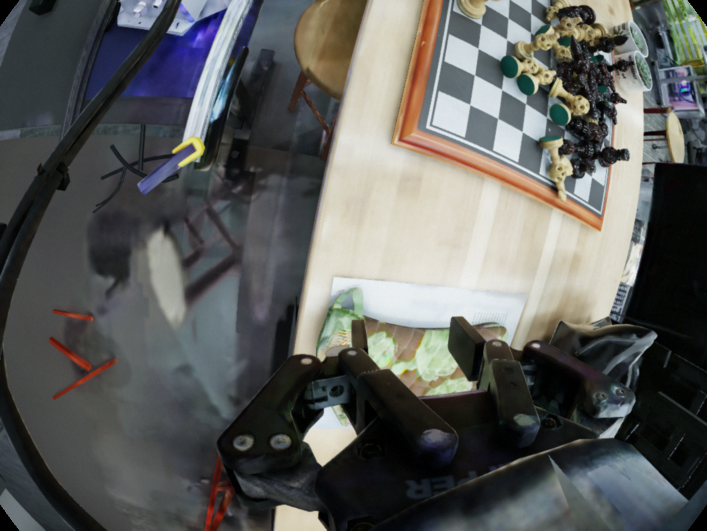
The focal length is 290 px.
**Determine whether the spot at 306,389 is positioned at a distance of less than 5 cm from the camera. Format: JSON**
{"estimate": false}

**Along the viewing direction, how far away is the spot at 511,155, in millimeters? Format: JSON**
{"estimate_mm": 291}

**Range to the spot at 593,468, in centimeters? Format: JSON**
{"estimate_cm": 2.5}

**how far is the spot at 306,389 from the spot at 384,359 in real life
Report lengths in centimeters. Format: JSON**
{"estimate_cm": 23.4}

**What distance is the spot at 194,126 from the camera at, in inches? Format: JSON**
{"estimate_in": 12.9}

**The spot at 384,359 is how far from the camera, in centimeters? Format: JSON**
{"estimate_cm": 32.3}

